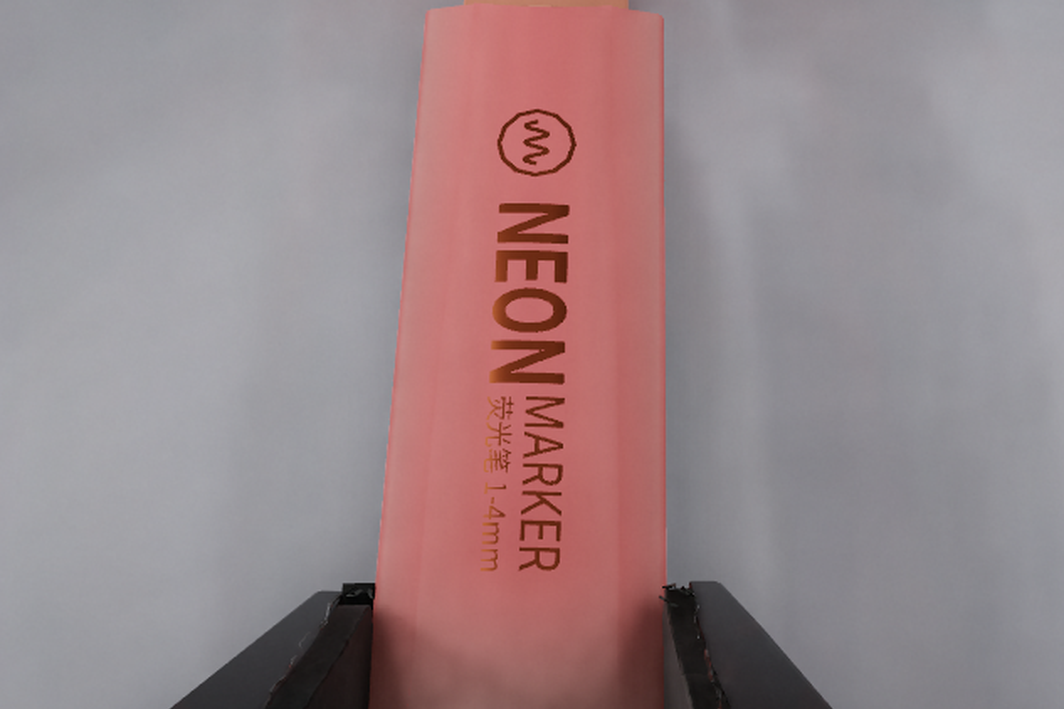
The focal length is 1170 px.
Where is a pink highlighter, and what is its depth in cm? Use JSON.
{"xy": [563, 422], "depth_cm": 9.7}
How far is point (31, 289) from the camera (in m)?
0.14
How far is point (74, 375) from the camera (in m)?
0.14
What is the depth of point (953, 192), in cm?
14.9
